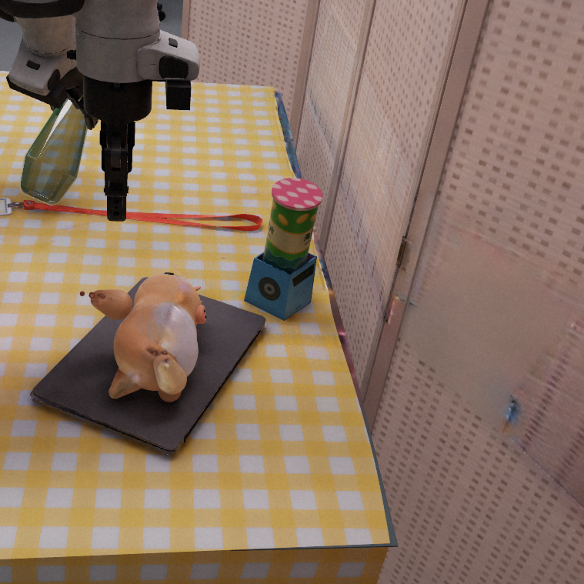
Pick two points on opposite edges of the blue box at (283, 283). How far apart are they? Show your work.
Physical size ≈ 10.4 cm
Opposite edges: (250, 275), (312, 290)
Size in pixels = √((312 - 250)² + (290 - 275)²) = 64 px
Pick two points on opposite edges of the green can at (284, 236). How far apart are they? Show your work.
Physical size ≈ 6.4 cm
Opposite edges: (267, 233), (310, 241)
Size in pixels = √((310 - 267)² + (241 - 233)²) = 44 px
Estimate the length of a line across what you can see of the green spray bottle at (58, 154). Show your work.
Physical size ≈ 8.7 cm
Opposite edges: (34, 139), (79, 168)
Size in pixels = √((79 - 34)² + (168 - 139)²) = 54 px
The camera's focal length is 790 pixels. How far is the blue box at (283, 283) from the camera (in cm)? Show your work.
Distance from the camera = focal length × physical size / size in pixels = 790 × 10.4 / 64 = 128.4 cm
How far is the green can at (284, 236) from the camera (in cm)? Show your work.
Distance from the camera = focal length × physical size / size in pixels = 790 × 6.4 / 44 = 114.9 cm
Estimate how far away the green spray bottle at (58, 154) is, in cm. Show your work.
Distance from the camera = focal length × physical size / size in pixels = 790 × 8.7 / 54 = 127.3 cm
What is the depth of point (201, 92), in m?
1.913
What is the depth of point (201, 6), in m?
2.307
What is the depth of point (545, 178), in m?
1.019
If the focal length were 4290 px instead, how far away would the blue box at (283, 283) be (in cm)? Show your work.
Distance from the camera = focal length × physical size / size in pixels = 4290 × 10.4 / 64 = 697.1 cm
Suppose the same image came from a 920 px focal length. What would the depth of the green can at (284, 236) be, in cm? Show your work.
Distance from the camera = focal length × physical size / size in pixels = 920 × 6.4 / 44 = 133.8 cm
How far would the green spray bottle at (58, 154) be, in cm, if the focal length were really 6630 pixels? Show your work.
Distance from the camera = focal length × physical size / size in pixels = 6630 × 8.7 / 54 = 1068.2 cm
